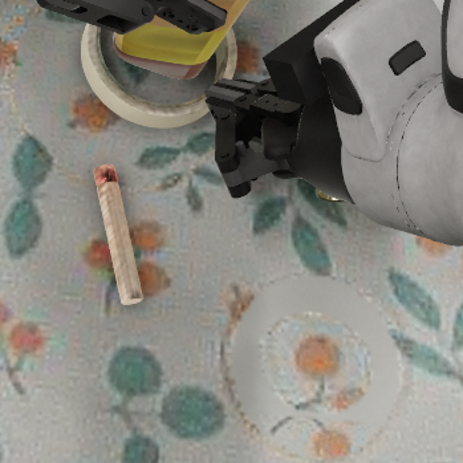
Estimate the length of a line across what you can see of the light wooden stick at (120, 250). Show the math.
True size ≈ 8.5 cm
Endpoints: (103, 164), (132, 303)
Size in pixels = sqrt((132 - 103)^2 + (303 - 164)^2) = 142 px
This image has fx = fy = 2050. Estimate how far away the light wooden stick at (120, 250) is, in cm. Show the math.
Distance = focal length * true size / size in pixels = 2050 * 8.5 / 142 = 122.7 cm
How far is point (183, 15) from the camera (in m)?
1.10
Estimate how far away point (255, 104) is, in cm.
114.7
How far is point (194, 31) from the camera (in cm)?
111.6
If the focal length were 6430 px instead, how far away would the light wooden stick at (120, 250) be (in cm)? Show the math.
Distance = focal length * true size / size in pixels = 6430 * 8.5 / 142 = 384.9 cm
